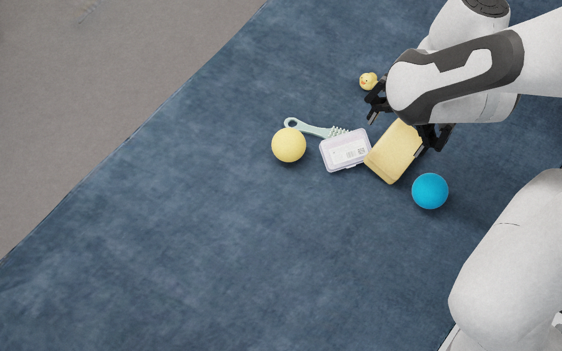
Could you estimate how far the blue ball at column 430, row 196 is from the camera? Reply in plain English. The camera is separated from the blue ball at column 430, row 196 by 1.44 metres.
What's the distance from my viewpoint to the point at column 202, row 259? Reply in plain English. The distance between the lens and the point at column 202, row 259 is 1.47 metres.
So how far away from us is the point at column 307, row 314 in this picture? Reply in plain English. From the viewpoint of this photo, the point at column 307, row 314 is 1.39 metres away.
